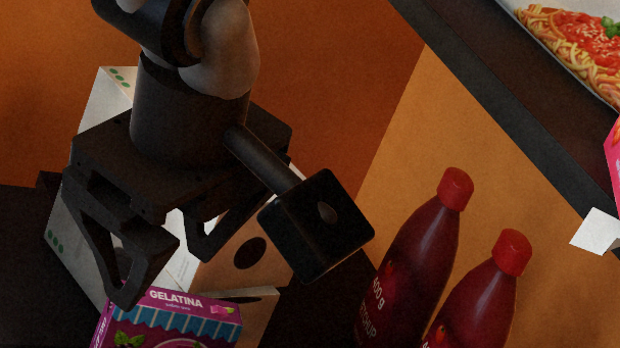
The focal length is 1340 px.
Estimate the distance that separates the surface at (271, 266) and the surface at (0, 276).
0.207m.
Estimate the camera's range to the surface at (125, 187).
0.641m.
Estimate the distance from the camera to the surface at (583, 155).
0.556m.
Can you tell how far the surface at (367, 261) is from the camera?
1.219m.
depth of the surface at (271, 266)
0.957m.
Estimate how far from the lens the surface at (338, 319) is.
1.116m.
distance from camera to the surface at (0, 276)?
0.995m.
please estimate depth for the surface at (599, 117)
0.602m.
